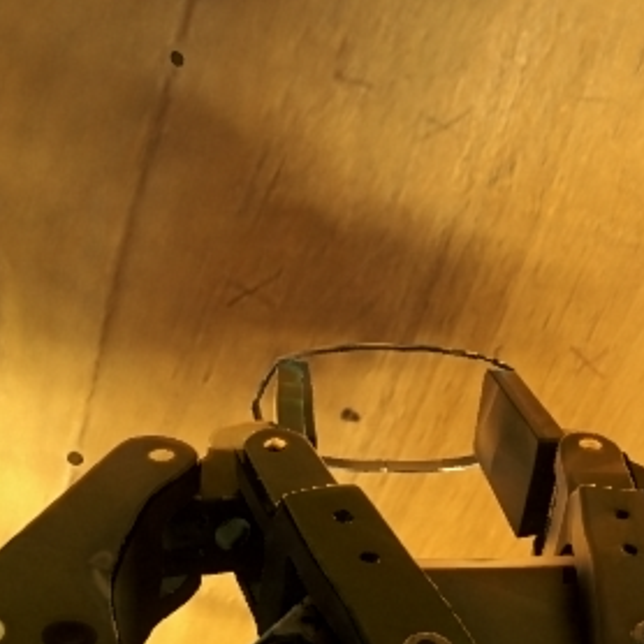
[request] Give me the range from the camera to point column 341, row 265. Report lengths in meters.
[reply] 0.207 meters
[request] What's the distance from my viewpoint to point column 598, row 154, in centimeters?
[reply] 19.6 centimeters
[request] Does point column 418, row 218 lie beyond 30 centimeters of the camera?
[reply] no
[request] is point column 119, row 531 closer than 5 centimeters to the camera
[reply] no
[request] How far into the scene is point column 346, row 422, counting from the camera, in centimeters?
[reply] 23.0 centimeters
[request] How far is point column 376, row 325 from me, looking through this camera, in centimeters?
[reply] 21.5 centimeters
